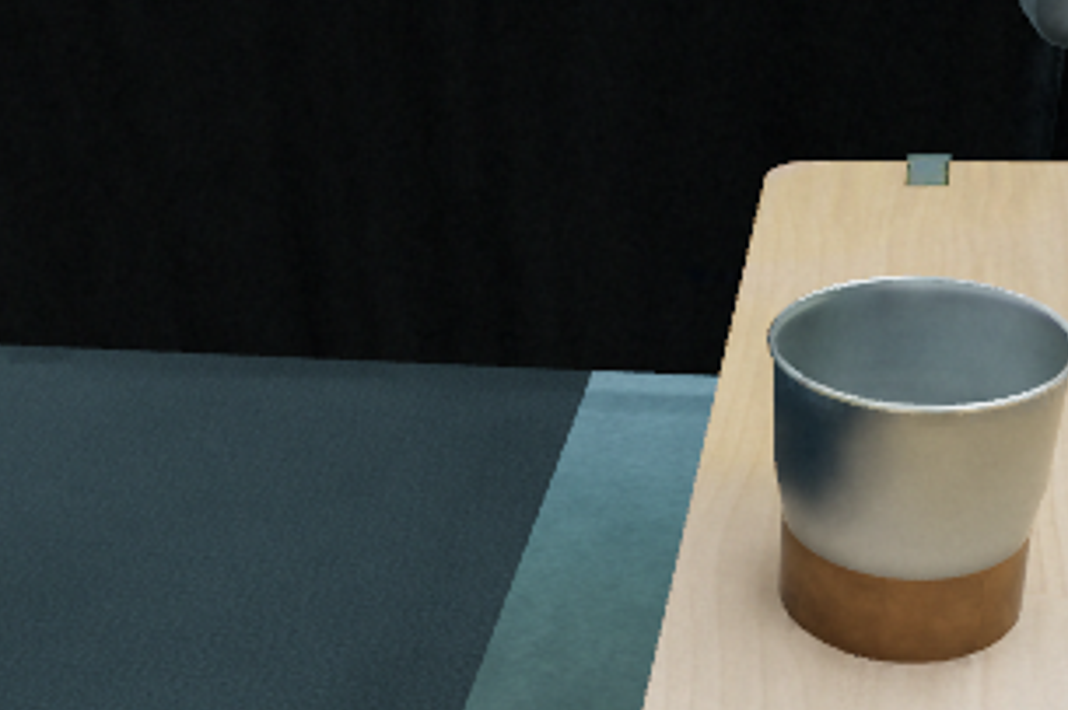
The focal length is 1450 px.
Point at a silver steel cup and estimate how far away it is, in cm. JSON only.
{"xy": [908, 515], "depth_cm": 36.6}
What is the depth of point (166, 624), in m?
1.442
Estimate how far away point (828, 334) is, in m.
0.413
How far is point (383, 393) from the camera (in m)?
1.827
